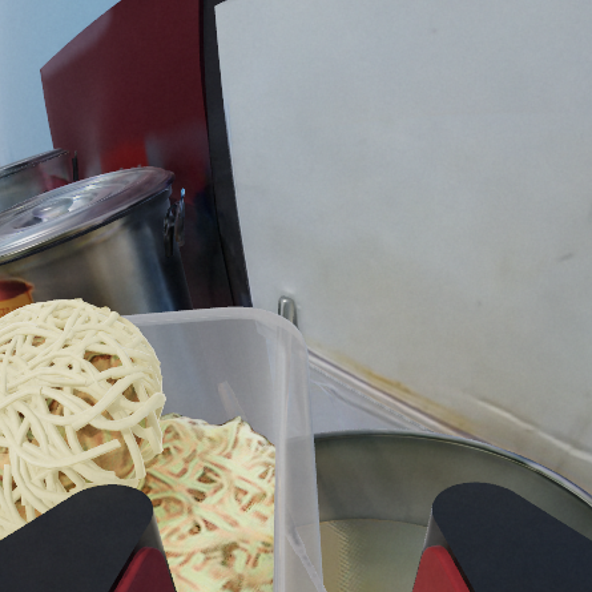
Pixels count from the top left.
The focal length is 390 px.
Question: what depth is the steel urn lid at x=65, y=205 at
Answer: The scene depth at the steel urn lid at x=65, y=205 is 18 inches.

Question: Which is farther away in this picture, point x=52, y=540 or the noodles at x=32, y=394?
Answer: Between point x=52, y=540 and the noodles at x=32, y=394, the one lying at greater depth is the noodles at x=32, y=394.

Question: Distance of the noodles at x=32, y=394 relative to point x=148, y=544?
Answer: The estimated distance from the noodles at x=32, y=394 to point x=148, y=544 is 4 inches.

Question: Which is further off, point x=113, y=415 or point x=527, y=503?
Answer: Of point x=113, y=415 and point x=527, y=503, the more remote from the camera is point x=113, y=415.

